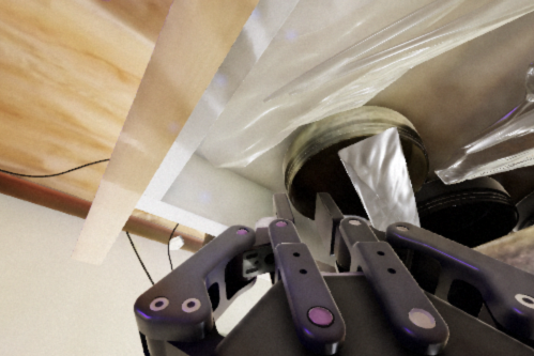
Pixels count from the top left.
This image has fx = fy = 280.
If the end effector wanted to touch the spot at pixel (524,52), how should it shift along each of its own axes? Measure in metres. 0.123 m to the right, then 0.087 m up, then 0.022 m forward
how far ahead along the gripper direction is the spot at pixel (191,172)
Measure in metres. 0.038 m
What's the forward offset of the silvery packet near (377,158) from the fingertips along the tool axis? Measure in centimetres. 1.8 cm
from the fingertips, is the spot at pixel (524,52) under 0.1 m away no
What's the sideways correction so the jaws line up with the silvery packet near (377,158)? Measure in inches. 2.0 in to the right
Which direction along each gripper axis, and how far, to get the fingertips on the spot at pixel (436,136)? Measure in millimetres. 103 mm to the right, then 35 mm up, then 48 mm forward
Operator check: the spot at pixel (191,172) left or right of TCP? left
